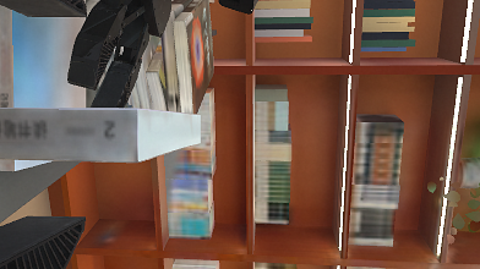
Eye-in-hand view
Could you tell me the side and height adjustment to line the gripper up with the spot at pixel 56,72 in mm? Just the number. Count right and up as positive. -144, 57
Estimate depth: the spot at pixel 56,72. In mm, please. Just the number. 461
